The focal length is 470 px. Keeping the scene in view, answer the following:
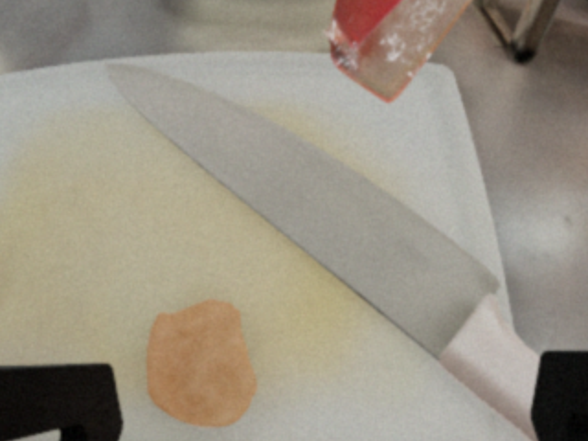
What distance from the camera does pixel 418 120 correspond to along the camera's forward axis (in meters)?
0.25

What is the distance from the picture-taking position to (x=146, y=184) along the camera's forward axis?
0.736 ft

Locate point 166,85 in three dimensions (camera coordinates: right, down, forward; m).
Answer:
(-0.073, -0.079, 0.260)

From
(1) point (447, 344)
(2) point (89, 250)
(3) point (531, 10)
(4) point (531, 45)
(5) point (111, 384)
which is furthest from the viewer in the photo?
(4) point (531, 45)

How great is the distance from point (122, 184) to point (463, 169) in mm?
173

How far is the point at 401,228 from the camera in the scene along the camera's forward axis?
0.681ft

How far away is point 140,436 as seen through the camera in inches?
6.34

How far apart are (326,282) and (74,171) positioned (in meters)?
0.14

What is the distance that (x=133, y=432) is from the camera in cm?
16.2

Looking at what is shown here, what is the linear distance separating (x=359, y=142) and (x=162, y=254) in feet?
0.37

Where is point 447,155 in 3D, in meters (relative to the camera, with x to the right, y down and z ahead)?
(0.081, -0.036, 0.241)

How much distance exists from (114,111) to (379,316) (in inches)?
7.20

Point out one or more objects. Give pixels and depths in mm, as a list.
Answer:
- white handled kitchen knife (480, 355): 166 mm
- flat tan chicken (206, 361): 164 mm

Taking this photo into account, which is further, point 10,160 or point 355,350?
point 10,160

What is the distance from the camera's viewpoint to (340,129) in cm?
24.6

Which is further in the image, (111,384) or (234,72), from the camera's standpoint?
(234,72)

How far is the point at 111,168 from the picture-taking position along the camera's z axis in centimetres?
23.0

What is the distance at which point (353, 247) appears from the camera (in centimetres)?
20.2
